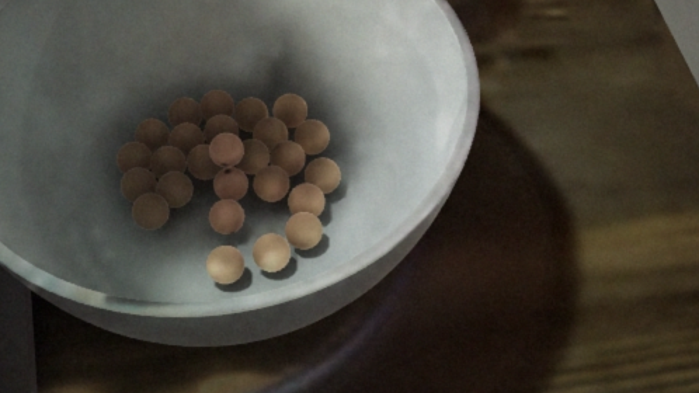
spatial distance the pale bead at (271, 254) to the point at (17, 351) (centimetres): 5.7
estimated depth of the pale bead at (271, 254) (centimetres): 25.0
depth to the point at (111, 229) (centimetres): 26.3
depth to the point at (146, 96) (centimetres): 28.3
the point at (155, 155) to the point at (142, 198) straight line (centimetres): 1.3
the point at (171, 56) observed depth (centimetres): 28.5
the point at (142, 198) depth from viewpoint (centimetres): 25.9
